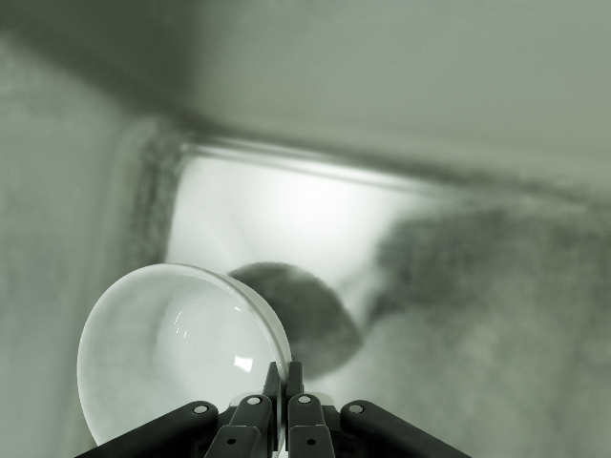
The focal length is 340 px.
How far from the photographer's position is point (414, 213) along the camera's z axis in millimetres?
195

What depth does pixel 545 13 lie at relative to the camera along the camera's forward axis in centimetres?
7.5

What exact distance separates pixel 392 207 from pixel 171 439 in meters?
0.153

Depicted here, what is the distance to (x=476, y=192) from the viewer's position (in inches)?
7.21

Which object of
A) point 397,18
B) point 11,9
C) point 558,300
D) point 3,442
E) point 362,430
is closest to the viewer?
point 397,18

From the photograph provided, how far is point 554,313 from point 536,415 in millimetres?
56

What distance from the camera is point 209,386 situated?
0.206 m

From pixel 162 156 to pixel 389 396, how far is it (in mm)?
219

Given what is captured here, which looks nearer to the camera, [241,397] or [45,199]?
[241,397]

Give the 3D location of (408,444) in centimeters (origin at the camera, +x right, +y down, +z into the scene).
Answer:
(3.0, 6.3, 9.9)

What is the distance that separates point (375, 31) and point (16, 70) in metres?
0.168

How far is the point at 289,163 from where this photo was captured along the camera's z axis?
217 mm

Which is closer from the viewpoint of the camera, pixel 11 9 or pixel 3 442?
pixel 11 9

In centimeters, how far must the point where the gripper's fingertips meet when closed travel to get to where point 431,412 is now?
9.3

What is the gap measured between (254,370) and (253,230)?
8.7 cm

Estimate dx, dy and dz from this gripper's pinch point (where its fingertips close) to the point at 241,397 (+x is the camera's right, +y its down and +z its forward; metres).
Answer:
(-0.017, -0.007, -0.032)

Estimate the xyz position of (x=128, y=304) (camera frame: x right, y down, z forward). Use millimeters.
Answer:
(-97, 42, 185)

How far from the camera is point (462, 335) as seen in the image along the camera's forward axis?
0.622 feet

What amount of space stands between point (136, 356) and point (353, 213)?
0.157 meters

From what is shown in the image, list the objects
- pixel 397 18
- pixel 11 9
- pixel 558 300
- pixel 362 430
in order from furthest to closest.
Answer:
1. pixel 558 300
2. pixel 11 9
3. pixel 362 430
4. pixel 397 18

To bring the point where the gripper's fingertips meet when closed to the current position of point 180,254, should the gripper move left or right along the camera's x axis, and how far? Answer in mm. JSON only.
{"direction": "left", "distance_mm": 80}

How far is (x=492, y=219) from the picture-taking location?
183 millimetres

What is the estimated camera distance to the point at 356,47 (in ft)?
0.345

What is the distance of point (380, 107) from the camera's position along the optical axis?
5.74 inches

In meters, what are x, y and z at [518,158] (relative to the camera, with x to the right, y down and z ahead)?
(0.102, -0.034, 0.163)

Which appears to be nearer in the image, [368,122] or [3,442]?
[368,122]

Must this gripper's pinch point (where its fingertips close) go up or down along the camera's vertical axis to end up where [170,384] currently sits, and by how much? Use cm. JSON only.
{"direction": "down", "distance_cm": 2.2}
